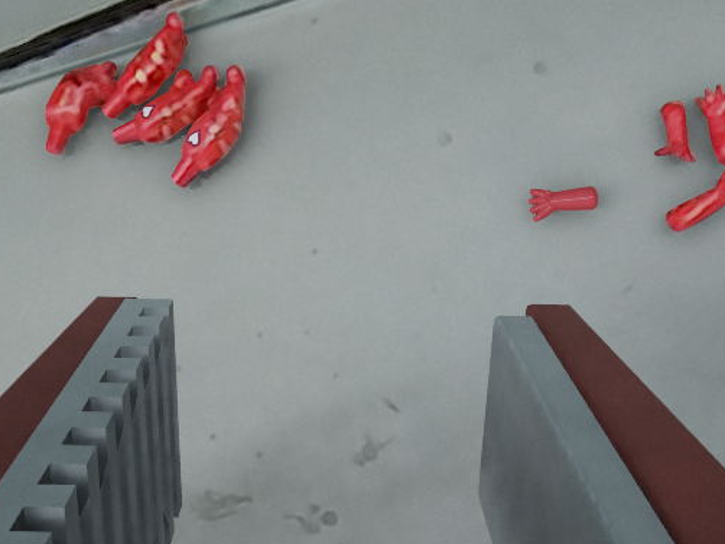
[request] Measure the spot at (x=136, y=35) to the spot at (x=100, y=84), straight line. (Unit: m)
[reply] Approximately 0.025 m.
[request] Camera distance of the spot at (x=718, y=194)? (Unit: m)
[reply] Its depth is about 0.249 m.
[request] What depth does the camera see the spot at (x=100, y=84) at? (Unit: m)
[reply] Approximately 0.293 m.
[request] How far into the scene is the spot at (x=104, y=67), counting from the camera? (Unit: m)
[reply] 0.297 m, roughly.
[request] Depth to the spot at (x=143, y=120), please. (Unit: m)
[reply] Estimated at 0.284 m.
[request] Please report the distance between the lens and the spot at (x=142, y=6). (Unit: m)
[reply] It's 0.297 m away.
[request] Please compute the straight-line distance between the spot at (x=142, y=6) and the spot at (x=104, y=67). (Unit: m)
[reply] About 0.026 m.
